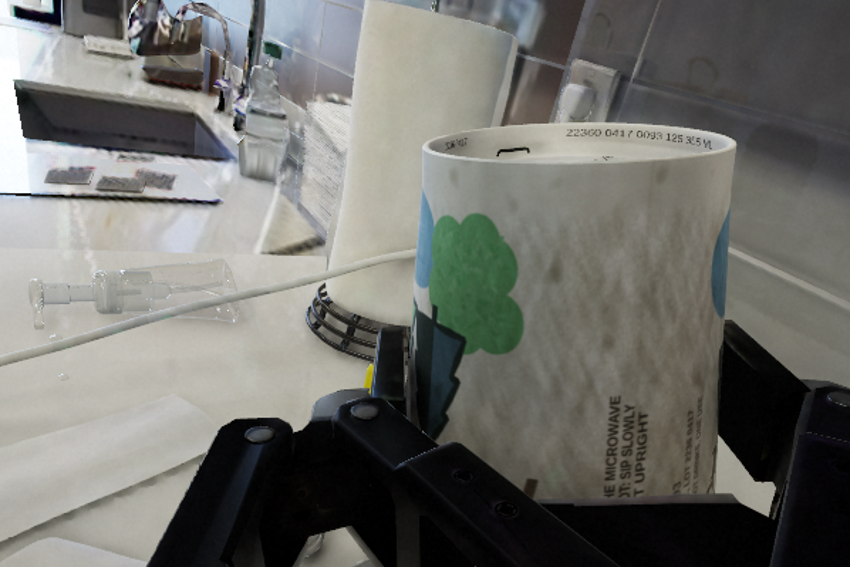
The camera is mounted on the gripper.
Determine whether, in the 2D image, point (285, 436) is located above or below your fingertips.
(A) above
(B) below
B
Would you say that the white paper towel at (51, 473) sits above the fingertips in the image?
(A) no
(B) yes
A
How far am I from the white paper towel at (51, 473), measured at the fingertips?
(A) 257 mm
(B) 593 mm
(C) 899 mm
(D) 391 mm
D
